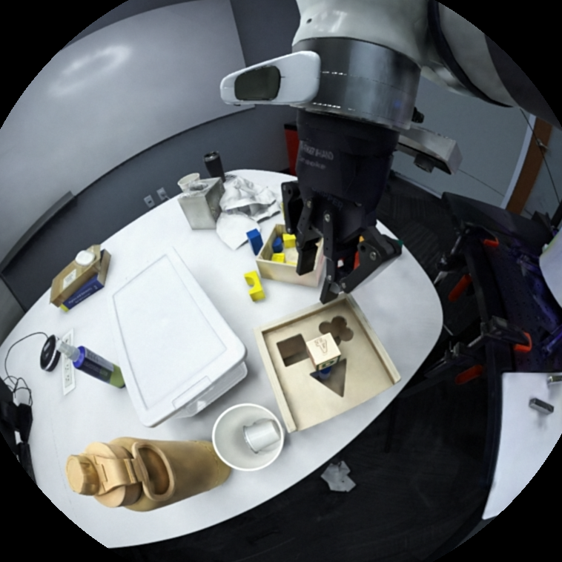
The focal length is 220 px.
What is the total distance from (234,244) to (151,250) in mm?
326

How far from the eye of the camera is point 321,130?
0.357 ft

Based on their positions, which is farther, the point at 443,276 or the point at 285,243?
the point at 285,243

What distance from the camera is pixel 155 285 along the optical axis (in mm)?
388

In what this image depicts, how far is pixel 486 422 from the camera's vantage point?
61.6 cm

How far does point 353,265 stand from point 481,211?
47.3 centimetres

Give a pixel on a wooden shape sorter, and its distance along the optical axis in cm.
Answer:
(283,348), 34.1 cm

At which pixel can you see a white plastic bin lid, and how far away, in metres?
(167, 317), 0.335 metres

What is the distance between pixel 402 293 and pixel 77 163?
2.125 meters

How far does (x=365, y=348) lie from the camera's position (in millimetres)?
249

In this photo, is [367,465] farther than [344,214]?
Yes

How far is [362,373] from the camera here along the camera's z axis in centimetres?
23.1

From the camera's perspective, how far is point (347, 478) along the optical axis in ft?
2.165

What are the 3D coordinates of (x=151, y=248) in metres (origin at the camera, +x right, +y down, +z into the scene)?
(-0.450, -0.112, 0.670)

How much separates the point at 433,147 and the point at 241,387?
0.429 metres

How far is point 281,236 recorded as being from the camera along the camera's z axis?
557 mm

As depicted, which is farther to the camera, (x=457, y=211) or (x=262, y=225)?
(x=262, y=225)

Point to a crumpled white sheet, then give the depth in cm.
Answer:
[238, 222], 62.1 cm

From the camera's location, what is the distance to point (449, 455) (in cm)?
59.0

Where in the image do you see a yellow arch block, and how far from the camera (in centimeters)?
[252,278], 47.9 centimeters

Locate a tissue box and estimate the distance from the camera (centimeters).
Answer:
(198, 210), 61.2 centimeters

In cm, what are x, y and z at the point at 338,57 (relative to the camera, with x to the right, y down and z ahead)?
(2.9, -11.5, 6.8)
